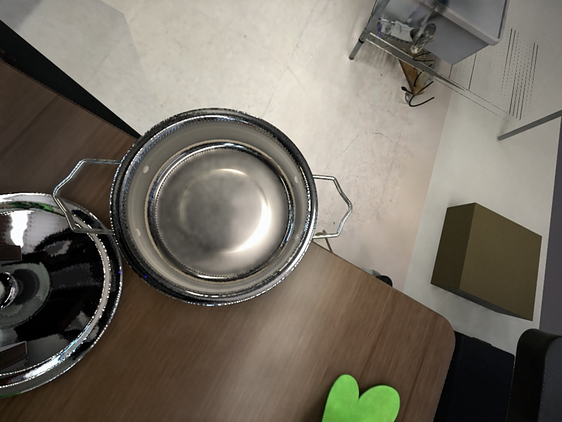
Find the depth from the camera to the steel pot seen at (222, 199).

About 14.0 centimeters

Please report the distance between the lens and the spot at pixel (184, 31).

About 91.6 centimeters

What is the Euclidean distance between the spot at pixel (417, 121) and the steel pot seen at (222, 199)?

About 127.3 centimeters

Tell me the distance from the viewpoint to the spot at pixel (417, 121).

About 109.9 centimeters

